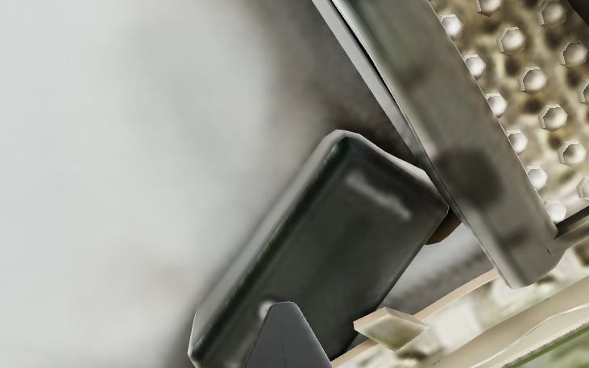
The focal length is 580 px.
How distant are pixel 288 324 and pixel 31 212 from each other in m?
0.102

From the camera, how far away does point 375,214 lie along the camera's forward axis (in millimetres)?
144

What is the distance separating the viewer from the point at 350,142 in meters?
0.140

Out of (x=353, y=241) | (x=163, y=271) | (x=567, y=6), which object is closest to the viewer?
(x=567, y=6)

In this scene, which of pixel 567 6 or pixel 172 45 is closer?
pixel 567 6

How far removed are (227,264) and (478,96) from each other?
9.7cm

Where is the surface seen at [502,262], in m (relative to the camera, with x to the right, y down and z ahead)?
(0.038, 0.014, 0.106)

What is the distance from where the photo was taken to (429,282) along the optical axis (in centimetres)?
17.6

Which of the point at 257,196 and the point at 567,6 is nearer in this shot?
the point at 567,6

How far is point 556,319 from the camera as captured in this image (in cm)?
15.4

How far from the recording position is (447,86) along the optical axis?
97 mm

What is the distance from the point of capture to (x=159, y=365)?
18.0 centimetres

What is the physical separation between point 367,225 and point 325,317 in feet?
0.089

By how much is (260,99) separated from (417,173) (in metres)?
0.046

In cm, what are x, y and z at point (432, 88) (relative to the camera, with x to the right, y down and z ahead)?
(2.3, -1.6, 9.7)

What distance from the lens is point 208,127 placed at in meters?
0.159

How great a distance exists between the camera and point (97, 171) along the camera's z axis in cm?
16.1

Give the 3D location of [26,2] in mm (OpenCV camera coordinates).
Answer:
(-68, -46, 148)

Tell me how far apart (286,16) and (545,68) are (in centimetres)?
7.2

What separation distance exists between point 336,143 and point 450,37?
0.049 metres

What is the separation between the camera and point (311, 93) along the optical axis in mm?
158

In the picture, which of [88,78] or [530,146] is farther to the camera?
[88,78]

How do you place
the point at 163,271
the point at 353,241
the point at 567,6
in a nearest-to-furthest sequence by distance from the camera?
the point at 567,6 → the point at 353,241 → the point at 163,271
